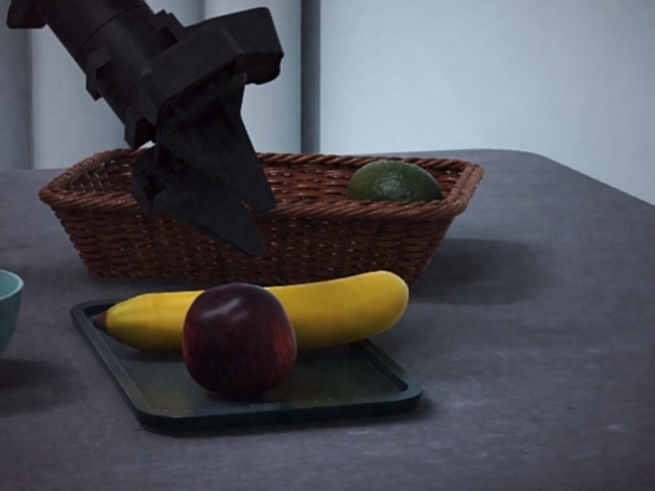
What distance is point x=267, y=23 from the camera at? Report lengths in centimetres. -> Around 129 cm.
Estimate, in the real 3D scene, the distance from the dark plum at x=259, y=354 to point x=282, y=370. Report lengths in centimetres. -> Around 2 cm.
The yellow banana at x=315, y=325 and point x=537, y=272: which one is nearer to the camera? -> The yellow banana at x=315, y=325.
